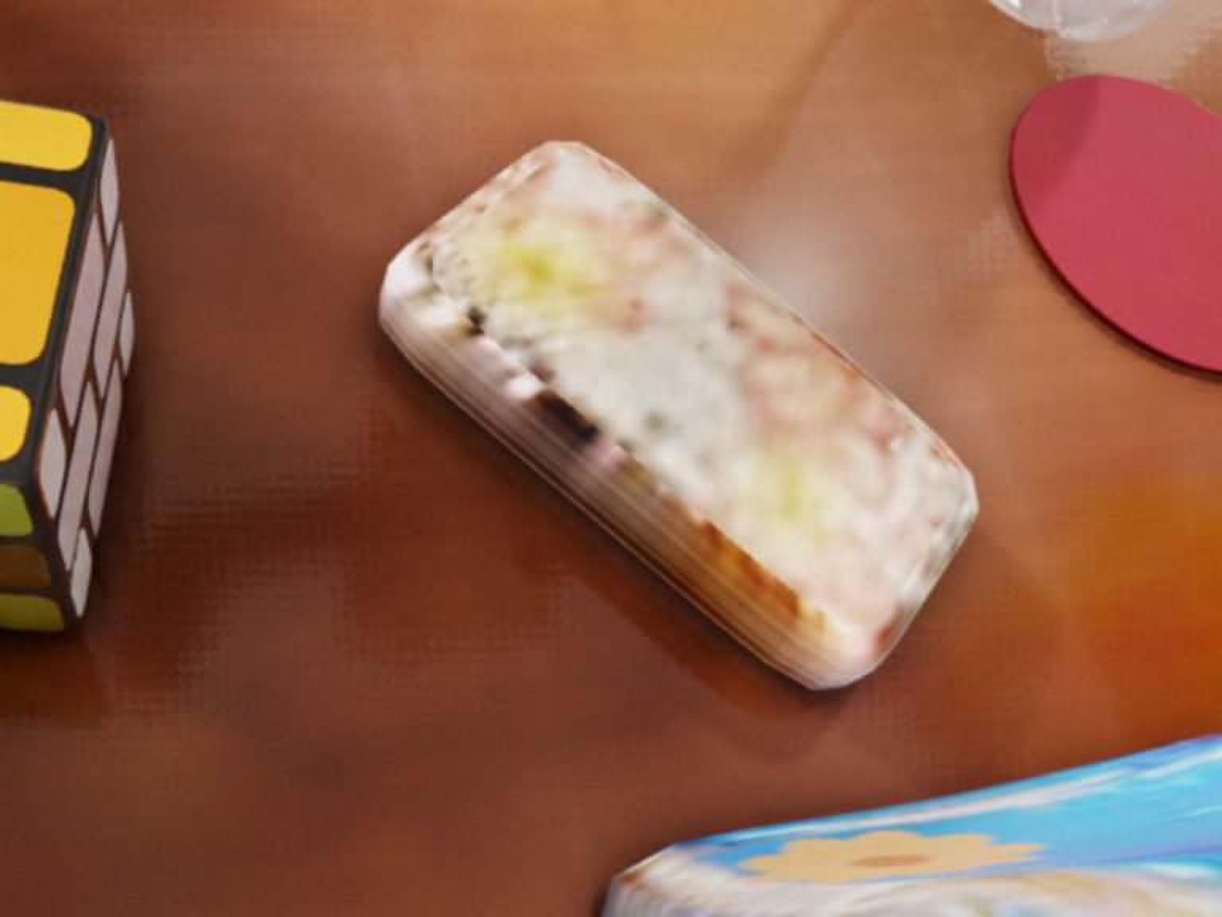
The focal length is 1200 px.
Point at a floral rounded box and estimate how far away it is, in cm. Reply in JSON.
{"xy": [774, 440], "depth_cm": 20.1}
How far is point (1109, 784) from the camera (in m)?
0.194
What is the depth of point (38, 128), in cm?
15.0
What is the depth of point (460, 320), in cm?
19.4
